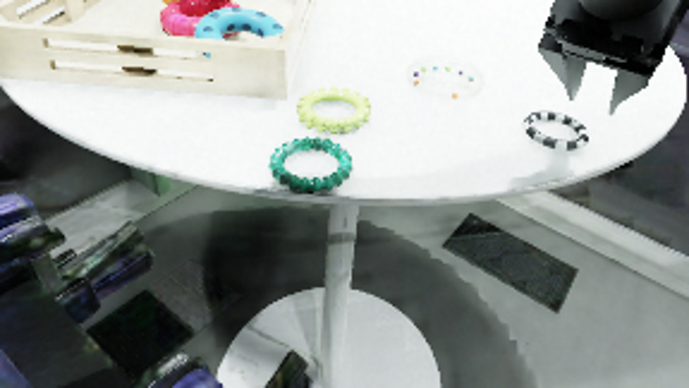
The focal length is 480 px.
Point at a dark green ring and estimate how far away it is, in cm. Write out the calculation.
Location: (338, 180)
Opposite edges: (268, 165), (351, 165)
Apparent size = 351 - 268 = 83 px
Physical size ≈ 6.2 cm
Distance from the camera = focal length × physical size / apparent size = 480 × 6.2 / 83 = 35.9 cm
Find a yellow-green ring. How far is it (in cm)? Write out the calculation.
Location: (362, 118)
Opposite edges: (297, 110), (370, 110)
Apparent size = 370 - 297 = 73 px
Physical size ≈ 6.5 cm
Distance from the camera = focal length × physical size / apparent size = 480 × 6.5 / 73 = 42.7 cm
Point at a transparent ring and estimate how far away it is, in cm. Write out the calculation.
Location: (453, 94)
Opposite edges: (407, 79), (485, 79)
Apparent size = 485 - 407 = 78 px
Physical size ≈ 8.0 cm
Distance from the camera = focal length × physical size / apparent size = 480 × 8.0 / 78 = 49.2 cm
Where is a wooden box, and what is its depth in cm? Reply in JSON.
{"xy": [125, 5], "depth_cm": 62.3}
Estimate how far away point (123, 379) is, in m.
0.334
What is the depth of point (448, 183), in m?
0.380
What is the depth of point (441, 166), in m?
0.398
